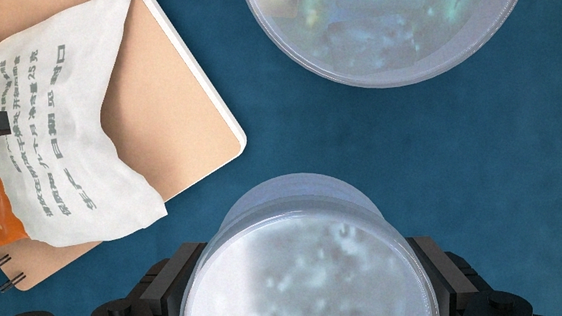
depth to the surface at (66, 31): 0.224 metres.
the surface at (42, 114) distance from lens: 0.212 metres.
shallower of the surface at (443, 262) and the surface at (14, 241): The surface at (443, 262).
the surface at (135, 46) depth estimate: 0.233 metres.
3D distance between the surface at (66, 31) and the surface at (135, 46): 0.029 metres.
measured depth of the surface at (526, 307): 0.103 metres.
